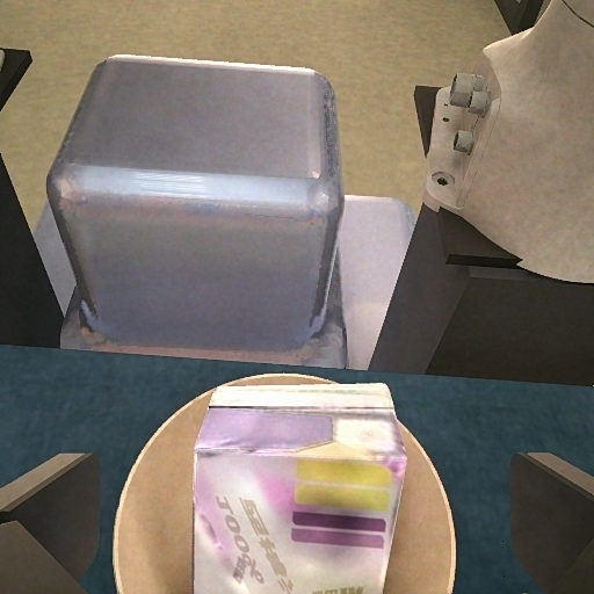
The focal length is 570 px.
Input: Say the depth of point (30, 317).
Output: It's roughly 55.4 cm from the lens.
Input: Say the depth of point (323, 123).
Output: It's roughly 42.7 cm from the lens.
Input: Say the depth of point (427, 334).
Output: It's roughly 45.5 cm from the lens.
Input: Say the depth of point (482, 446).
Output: It's roughly 28.8 cm from the lens.
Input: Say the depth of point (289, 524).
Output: It's roughly 19.1 cm from the lens.
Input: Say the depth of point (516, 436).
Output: It's roughly 29.2 cm from the lens.
